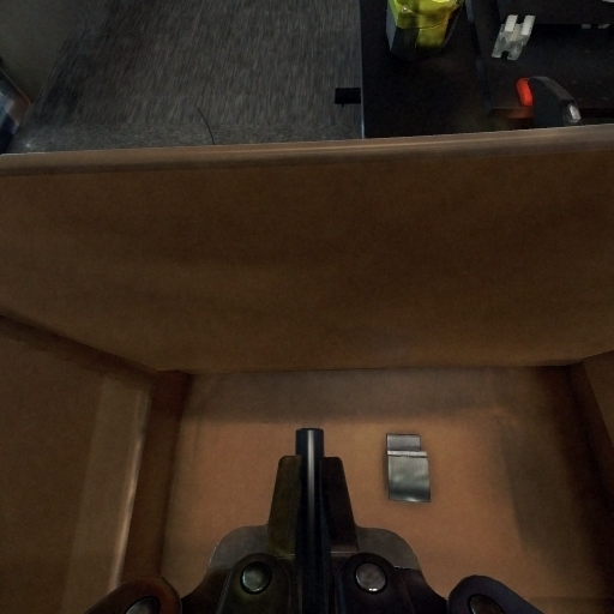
closer to viewer point (432, 379) vs point (269, 186) = Point (269, 186)
relative depth point (432, 347) wrt point (7, 415) = 0.050m
point (437, 479) distance to camera = 0.260m
front-most of the metal bracket near (405, 485), point (367, 191) = Point (367, 191)
distance between the metal bracket near (405, 485) and point (7, 415) = 0.250m
point (167, 154) camera depth = 0.063m
